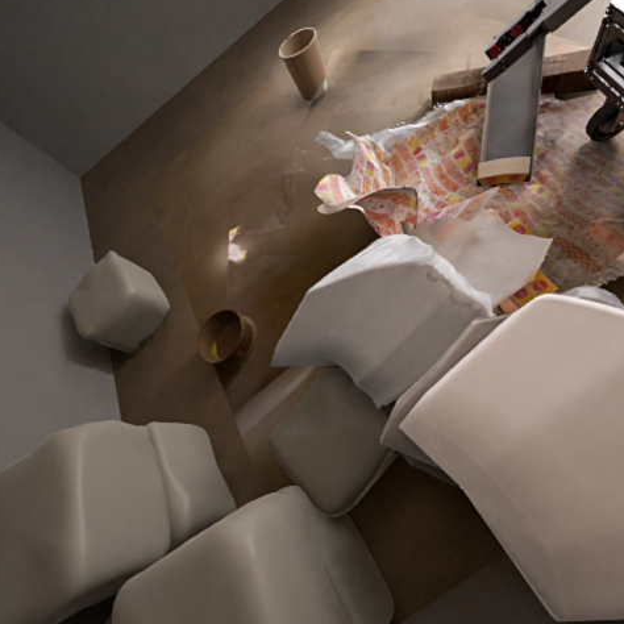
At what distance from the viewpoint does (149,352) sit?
1608mm

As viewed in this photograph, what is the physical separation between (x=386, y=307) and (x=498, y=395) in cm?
33.5

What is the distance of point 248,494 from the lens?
1092 millimetres

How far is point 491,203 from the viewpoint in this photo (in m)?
1.105

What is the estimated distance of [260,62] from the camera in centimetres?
234.5

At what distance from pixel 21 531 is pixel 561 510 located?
110.2 centimetres

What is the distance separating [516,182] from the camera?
110.1cm

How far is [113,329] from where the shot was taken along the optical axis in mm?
1470

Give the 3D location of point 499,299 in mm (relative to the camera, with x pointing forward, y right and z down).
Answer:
(775, 525, -34)

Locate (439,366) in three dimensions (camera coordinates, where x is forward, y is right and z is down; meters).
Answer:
(0.538, 0.246, 0.104)

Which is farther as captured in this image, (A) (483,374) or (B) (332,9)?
(B) (332,9)

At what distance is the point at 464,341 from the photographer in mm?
509

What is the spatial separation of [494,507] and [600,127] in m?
1.323

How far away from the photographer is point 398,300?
0.687 metres

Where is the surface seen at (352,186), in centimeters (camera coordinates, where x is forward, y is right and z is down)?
(117.2, 17.3, -49.8)

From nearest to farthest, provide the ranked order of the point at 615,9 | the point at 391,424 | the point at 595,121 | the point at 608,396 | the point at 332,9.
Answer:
1. the point at 608,396
2. the point at 391,424
3. the point at 615,9
4. the point at 595,121
5. the point at 332,9

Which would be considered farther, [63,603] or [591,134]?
[591,134]

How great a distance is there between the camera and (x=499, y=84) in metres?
1.225

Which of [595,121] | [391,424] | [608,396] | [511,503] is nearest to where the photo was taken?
[608,396]

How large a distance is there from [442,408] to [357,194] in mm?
947

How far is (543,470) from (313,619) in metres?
0.484

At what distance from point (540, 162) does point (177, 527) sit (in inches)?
69.62

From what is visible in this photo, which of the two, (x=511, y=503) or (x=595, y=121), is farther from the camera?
(x=595, y=121)
